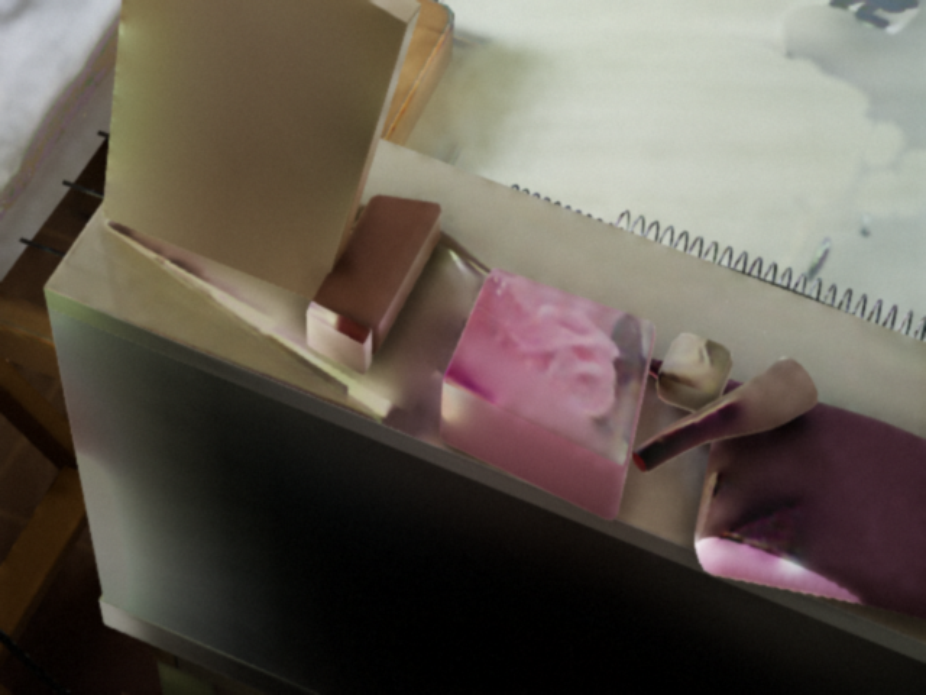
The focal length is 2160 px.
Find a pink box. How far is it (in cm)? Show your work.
Pixel: (572, 364)
Endpoints: (451, 358), (636, 422)
Apparent size = √((636 - 451)² + (422 - 358)²) = 196 px
Physical size ≈ 7.2 cm
Distance from the camera = focal length · physical size / apparent size = 2160 · 7.2 / 196 = 79.3 cm
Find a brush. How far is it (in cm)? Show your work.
Pixel: (770, 404)
Endpoints: (693, 334), (729, 438)
Apparent size = √((729 - 693)² + (438 - 334)²) = 110 px
Physical size ≈ 4.2 cm
Distance from the camera = focal length · physical size / apparent size = 2160 · 4.2 / 110 = 82.5 cm
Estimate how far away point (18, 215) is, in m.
1.154
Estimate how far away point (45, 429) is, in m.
1.785
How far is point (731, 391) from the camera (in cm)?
78.9
